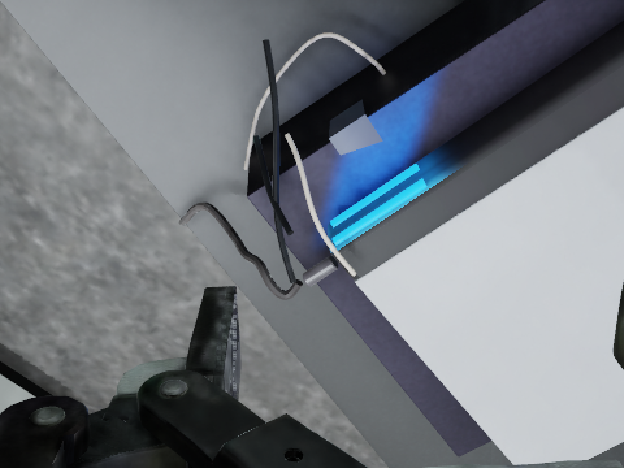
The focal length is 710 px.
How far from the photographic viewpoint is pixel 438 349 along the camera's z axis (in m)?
0.49

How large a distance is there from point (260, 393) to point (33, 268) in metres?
0.61

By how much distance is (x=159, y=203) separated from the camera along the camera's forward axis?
57.48 inches

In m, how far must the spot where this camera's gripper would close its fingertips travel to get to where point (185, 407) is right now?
0.08

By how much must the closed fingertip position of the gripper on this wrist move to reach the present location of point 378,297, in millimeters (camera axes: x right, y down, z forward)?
(19, 27, 295)

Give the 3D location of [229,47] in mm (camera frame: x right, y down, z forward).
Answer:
(-60, -137, 519)

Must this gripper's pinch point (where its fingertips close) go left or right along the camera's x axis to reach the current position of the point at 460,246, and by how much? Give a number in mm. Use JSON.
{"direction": "right", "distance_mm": 69}

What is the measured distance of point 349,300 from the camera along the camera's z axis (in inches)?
20.42

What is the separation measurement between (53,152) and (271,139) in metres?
0.98

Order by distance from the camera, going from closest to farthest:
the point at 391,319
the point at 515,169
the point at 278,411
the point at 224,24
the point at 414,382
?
the point at 515,169 → the point at 391,319 → the point at 224,24 → the point at 414,382 → the point at 278,411

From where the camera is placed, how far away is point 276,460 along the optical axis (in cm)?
8.9

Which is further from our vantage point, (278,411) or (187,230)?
(278,411)

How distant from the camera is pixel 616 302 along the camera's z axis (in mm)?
476

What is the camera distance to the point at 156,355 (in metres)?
1.65

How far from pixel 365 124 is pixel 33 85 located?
105.4 cm

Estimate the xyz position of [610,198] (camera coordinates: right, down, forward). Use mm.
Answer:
(183, -22, 439)

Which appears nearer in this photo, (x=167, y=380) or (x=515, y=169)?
(x=167, y=380)

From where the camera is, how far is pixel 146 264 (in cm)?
152.8

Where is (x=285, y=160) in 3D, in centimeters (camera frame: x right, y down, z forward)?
(-1.8, -5.0, 48.1)

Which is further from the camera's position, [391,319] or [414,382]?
[414,382]

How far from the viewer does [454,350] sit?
1.606 feet

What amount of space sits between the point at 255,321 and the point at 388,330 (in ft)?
3.65

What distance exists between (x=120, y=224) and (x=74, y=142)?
19.6cm

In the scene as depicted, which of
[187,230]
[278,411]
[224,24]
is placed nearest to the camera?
[224,24]

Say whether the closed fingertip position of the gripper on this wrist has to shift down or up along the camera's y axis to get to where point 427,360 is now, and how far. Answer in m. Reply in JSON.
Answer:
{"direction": "down", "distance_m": 0.073}

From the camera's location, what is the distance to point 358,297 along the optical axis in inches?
20.38

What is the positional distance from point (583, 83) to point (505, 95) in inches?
2.12
